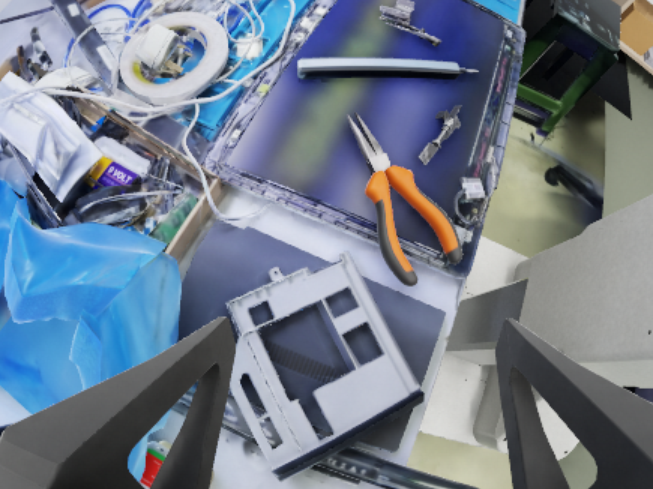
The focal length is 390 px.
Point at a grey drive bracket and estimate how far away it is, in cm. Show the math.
Pixel: (383, 387)
Opposite edges: (268, 282), (354, 443)
Apparent size = √((354 - 268)² + (443 - 282)²) = 183 px
True size ≈ 14.3 cm
Depth = focal length × true size / apparent size = 390 × 14.3 / 183 = 30.5 cm
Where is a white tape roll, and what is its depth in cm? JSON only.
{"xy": [213, 60], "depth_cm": 32.3}
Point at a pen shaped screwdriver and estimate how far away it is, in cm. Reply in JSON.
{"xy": [385, 71], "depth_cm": 35.9}
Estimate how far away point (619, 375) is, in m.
0.382
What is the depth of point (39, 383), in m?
0.224
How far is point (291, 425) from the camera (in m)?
0.271
